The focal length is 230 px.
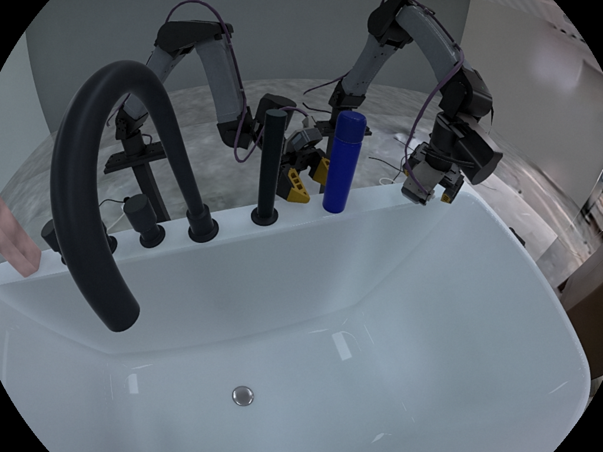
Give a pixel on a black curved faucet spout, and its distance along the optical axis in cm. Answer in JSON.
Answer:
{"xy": [72, 168], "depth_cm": 5.8}

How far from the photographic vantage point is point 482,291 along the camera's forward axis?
0.465 metres

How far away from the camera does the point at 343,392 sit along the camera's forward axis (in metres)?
0.587

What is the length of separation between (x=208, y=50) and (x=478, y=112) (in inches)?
18.40

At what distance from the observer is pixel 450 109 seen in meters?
0.267

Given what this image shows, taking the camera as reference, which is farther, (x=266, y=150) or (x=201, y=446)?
(x=201, y=446)

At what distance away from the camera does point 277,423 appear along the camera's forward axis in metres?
0.509

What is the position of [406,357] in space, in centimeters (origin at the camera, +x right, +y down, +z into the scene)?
(32.4, 40.9, 59.5)

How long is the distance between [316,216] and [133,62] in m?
0.354

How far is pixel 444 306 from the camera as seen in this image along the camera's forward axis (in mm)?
542

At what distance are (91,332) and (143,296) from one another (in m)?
0.295

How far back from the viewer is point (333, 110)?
63.9 centimetres

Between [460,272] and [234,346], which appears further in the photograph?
[234,346]

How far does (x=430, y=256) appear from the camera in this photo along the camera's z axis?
60.9 cm

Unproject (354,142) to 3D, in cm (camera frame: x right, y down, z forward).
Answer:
(7.5, -12.0, 31.3)

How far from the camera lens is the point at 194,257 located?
1.194ft

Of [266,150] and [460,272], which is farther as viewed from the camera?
[460,272]

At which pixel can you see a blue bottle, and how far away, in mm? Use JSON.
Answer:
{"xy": [339, 180], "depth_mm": 365}

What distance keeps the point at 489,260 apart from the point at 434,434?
20.55 inches
